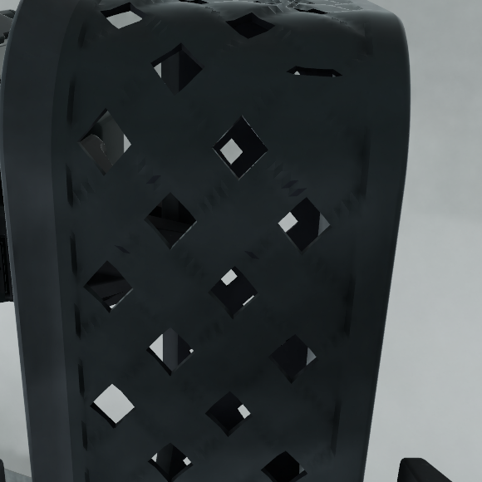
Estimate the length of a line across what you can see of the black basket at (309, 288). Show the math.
Real size ≈ 6.1 cm
Edges: (7, 234), (393, 273)
Apparent size = √((393 - 7)² + (273 - 234)²) = 388 px
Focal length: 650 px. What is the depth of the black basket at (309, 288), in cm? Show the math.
Depth = focal length · real size / apparent size = 650 · 6.1 / 388 = 10.2 cm
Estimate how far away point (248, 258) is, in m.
0.103
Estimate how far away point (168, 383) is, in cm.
11.3
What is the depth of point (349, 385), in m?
0.109
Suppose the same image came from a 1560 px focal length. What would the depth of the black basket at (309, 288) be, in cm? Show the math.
Depth = focal length · real size / apparent size = 1560 · 6.1 / 388 = 24.5 cm
